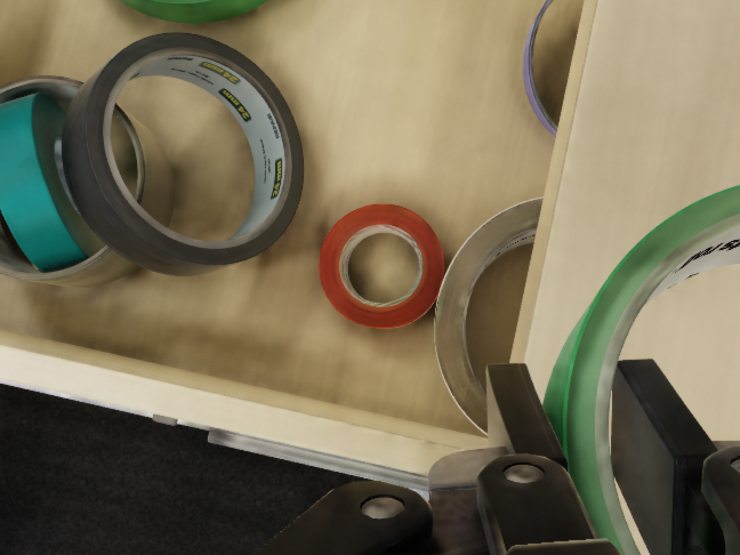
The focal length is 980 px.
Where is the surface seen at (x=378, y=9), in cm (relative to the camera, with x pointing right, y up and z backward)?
(0.4, 12.1, -43.9)

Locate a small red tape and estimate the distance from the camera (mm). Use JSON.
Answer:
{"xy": [339, 287], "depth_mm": 411}

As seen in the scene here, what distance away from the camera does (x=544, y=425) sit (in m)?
0.141

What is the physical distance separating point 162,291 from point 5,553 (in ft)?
2.778

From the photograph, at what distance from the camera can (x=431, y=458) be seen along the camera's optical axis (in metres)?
0.342

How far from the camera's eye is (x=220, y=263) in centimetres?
38.2

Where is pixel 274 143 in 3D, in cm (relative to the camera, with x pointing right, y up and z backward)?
(-4.1, 5.7, -41.6)

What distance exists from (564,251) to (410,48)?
0.634 feet

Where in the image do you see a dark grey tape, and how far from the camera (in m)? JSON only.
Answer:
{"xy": [90, 183], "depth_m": 0.361}

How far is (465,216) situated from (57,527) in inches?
34.74

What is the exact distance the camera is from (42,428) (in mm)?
1159

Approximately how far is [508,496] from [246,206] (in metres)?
0.330

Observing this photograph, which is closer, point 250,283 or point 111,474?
point 250,283

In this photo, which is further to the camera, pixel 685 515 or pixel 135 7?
pixel 135 7

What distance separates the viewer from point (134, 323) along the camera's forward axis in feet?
1.421

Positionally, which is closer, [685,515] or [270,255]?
[685,515]

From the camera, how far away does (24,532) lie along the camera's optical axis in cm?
115.1

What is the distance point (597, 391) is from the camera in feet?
0.496

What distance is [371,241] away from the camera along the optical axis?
431mm
